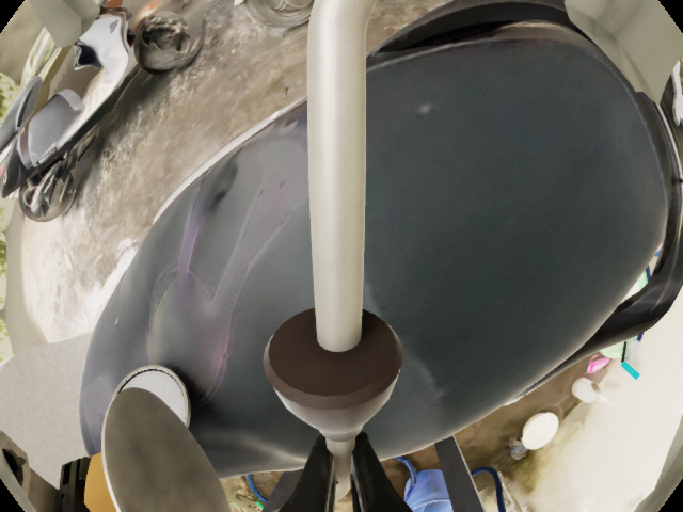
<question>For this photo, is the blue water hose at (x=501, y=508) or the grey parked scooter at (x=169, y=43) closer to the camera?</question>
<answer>The blue water hose</answer>
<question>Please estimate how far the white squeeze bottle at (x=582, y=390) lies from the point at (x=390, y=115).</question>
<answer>Roughly 1.29 metres</answer>
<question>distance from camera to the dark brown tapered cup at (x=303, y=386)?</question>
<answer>Roughly 0.04 metres</answer>
